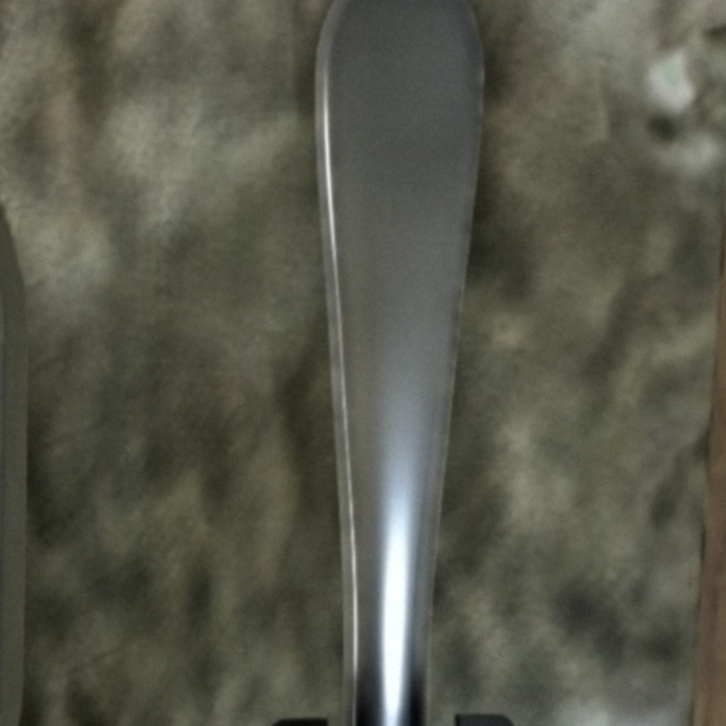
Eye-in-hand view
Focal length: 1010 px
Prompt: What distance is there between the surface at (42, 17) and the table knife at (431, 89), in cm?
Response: 7.6

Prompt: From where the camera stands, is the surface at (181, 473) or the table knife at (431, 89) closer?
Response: table knife at (431, 89)

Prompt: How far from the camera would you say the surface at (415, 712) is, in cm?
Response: 11.9

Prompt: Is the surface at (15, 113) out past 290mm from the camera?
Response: no

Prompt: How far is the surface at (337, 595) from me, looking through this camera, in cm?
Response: 15.7

